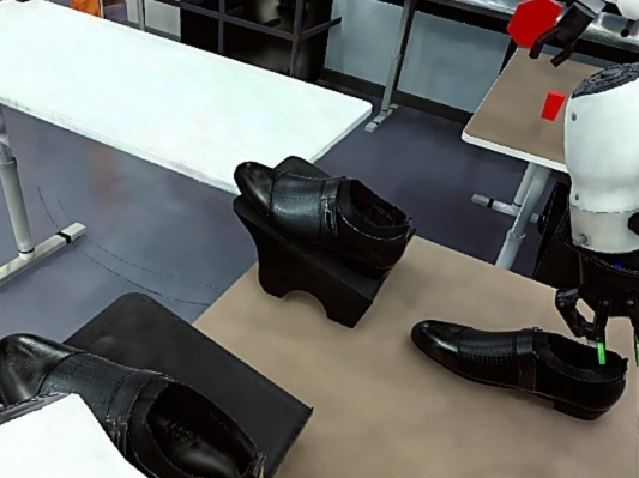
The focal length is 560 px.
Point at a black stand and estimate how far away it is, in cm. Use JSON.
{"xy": [318, 266], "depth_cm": 78.7}
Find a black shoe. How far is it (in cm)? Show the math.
Position in the image: (345, 209)
Edge pixels: (237, 166), (405, 250)
Span in pixels = √((405 − 237)² + (250 − 166)²) = 188 px
Actual span ≈ 27.3 cm
Depth = focal length × actual span / span in pixels = 560 × 27.3 / 188 = 81.3 cm
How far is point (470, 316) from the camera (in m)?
0.88
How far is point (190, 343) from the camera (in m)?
0.62
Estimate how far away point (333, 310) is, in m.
0.81
